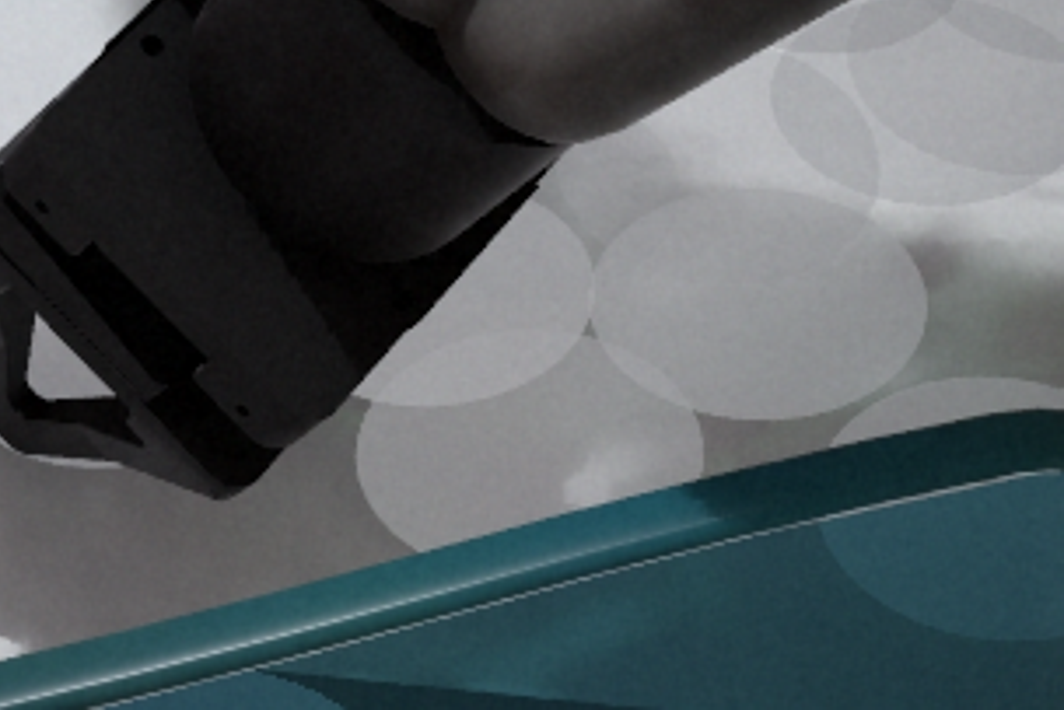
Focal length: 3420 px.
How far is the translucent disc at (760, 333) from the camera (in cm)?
64.2
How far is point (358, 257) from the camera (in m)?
0.546
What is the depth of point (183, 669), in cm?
47.3
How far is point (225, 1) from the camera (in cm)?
54.1
